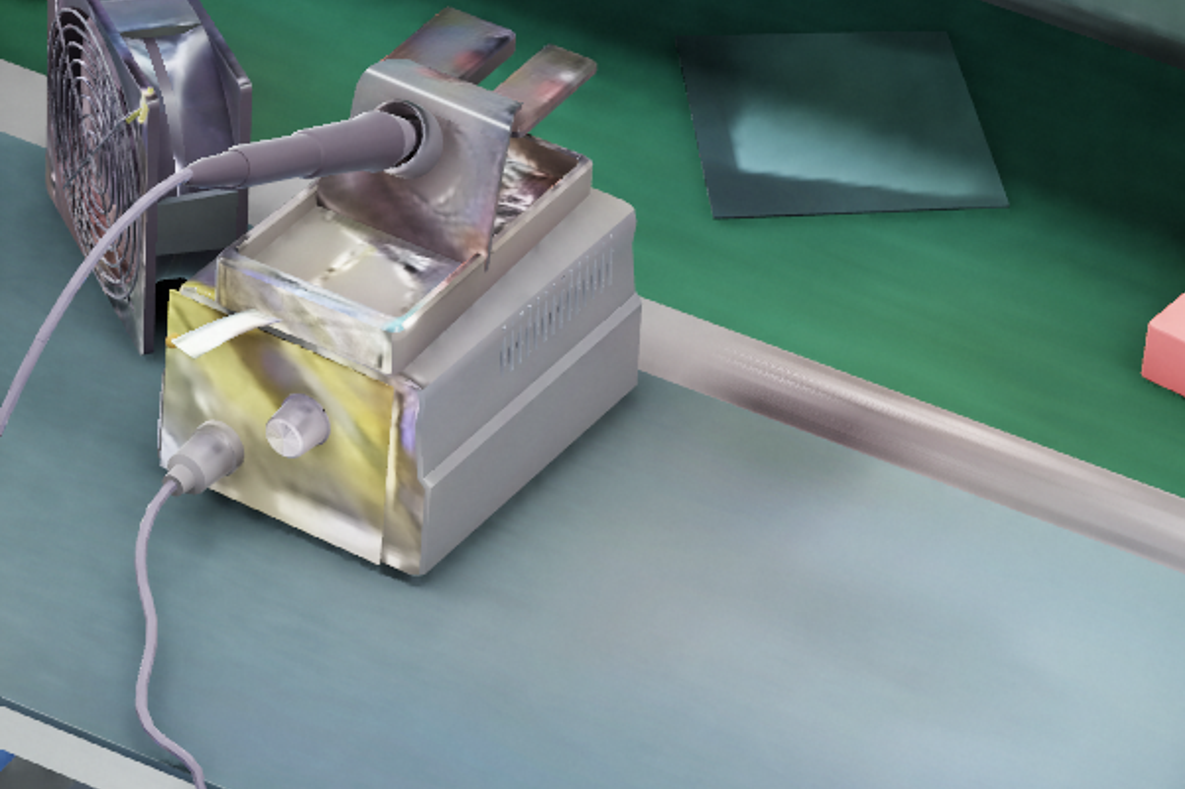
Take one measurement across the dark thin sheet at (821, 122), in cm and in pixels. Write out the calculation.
Actual size ≈ 12.0 cm
Opposite edges: (695, 127), (977, 117)
Size in pixels = √((977 - 695)² + (127 - 117)²) = 282 px
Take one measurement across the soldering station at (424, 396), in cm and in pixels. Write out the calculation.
Actual size ≈ 18.8 cm
Opposite edges: (157, 447), (637, 356)
Size in pixels = √((637 - 157)² + (447 - 356)²) = 489 px
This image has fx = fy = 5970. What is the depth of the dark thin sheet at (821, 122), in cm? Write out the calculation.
Depth = focal length · actual size / size in pixels = 5970 · 12.0 / 282 = 254.0 cm
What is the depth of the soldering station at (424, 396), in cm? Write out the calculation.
Depth = focal length · actual size / size in pixels = 5970 · 18.8 / 489 = 229.5 cm
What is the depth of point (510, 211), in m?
2.243
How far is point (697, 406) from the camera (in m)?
2.305
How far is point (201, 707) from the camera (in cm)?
213.8
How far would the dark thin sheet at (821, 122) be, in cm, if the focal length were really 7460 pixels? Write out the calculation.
Depth = focal length · actual size / size in pixels = 7460 · 12.0 / 282 = 317.4 cm
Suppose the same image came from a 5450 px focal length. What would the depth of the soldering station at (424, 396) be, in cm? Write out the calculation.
Depth = focal length · actual size / size in pixels = 5450 · 18.8 / 489 = 209.5 cm
